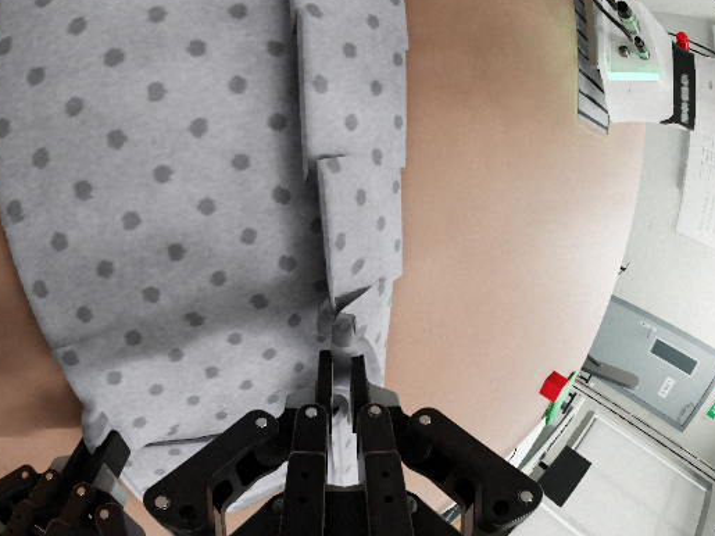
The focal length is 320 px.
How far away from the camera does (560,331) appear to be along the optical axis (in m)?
0.567

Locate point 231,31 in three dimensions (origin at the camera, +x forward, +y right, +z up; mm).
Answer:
(106, -53, 103)

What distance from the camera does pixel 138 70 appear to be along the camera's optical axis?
0.092 meters

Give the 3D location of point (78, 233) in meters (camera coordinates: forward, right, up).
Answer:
(0.100, -0.118, 0.015)

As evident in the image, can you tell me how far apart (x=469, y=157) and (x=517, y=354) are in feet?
1.130

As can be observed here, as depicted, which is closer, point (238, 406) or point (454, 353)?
point (238, 406)

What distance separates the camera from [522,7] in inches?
8.07

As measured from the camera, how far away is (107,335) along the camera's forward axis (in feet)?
0.387

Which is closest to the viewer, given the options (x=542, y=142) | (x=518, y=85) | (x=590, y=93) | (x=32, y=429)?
(x=32, y=429)

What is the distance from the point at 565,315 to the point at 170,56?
697 millimetres

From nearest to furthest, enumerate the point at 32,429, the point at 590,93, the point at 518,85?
the point at 32,429 < the point at 518,85 < the point at 590,93

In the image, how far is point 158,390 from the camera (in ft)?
0.469

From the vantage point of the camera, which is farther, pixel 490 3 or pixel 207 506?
pixel 490 3

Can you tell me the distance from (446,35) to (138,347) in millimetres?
260

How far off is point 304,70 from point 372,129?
50 mm

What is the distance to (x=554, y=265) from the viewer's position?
0.408 meters

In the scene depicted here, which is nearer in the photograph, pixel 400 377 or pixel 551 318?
pixel 400 377

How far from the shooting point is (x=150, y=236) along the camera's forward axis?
0.121m

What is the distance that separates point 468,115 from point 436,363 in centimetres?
22.3

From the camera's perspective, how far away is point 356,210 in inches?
6.11

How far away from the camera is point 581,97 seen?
1.061ft

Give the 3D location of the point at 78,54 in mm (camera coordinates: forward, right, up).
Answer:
(73, -109, 87)

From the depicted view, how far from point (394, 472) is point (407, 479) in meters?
0.411
